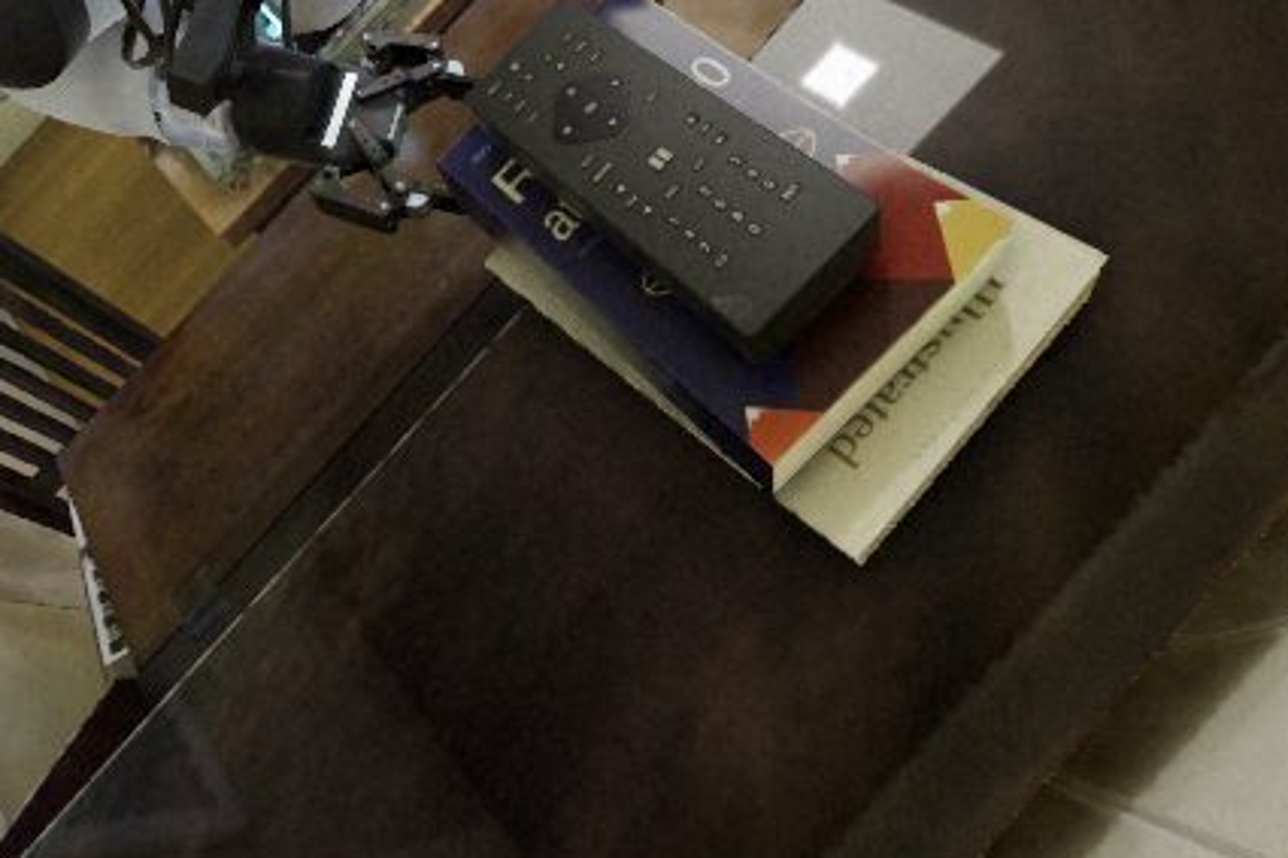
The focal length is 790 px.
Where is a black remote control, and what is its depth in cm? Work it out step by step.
Position in the image: (571, 119)
Edges: (612, 242), (730, 103)
Size in pixels = sqrt((730 - 612)^2 + (242 - 103)^2) = 182 px
Actual size ≈ 5.9 cm
Distance = focal length * actual size / size in pixels = 790 * 5.9 / 182 = 25.6 cm
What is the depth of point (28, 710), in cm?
117.1
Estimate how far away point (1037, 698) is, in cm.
24.7
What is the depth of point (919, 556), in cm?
27.2
